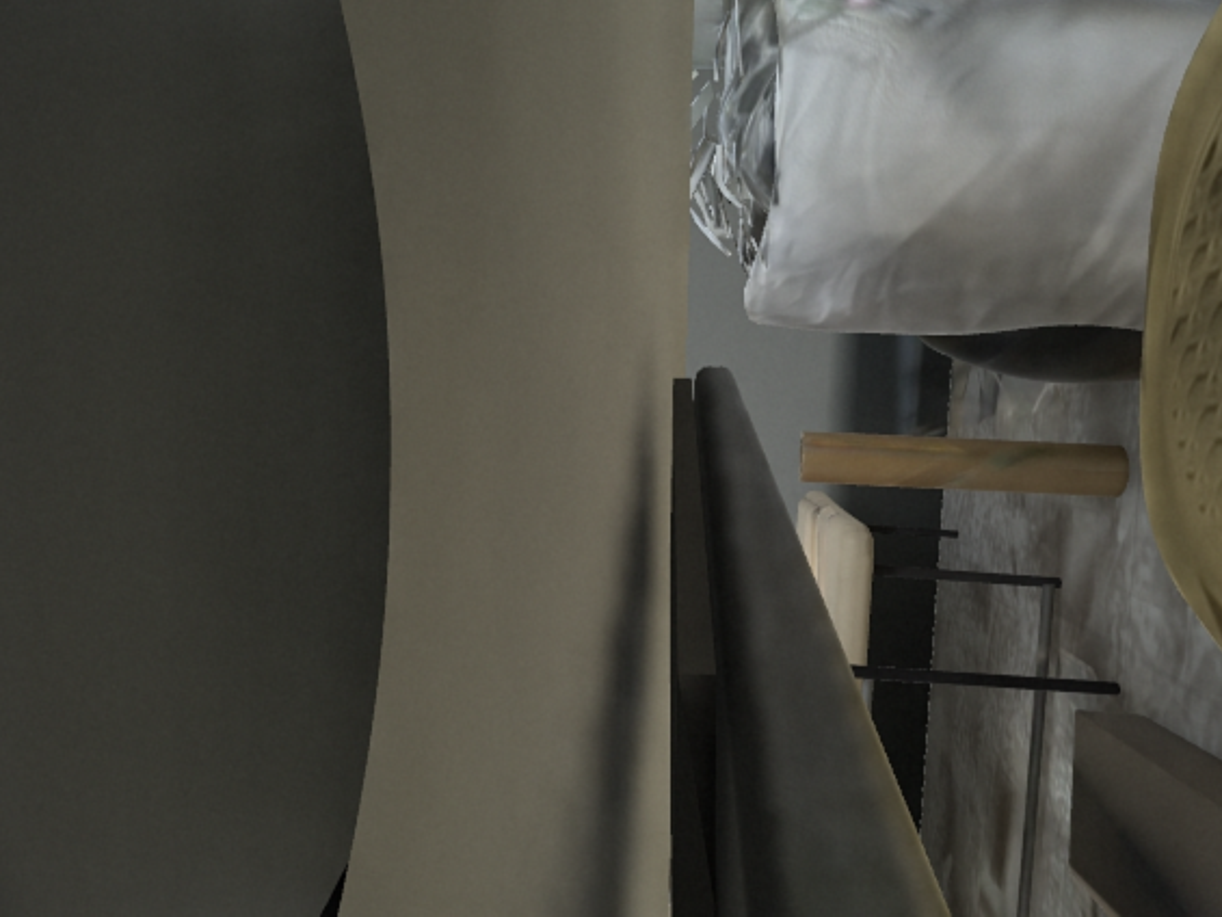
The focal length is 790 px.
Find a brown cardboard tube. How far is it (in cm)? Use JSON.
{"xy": [1076, 476], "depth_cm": 132.6}
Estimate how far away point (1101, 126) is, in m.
0.667
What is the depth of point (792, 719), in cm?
3.7
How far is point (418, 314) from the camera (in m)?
0.018
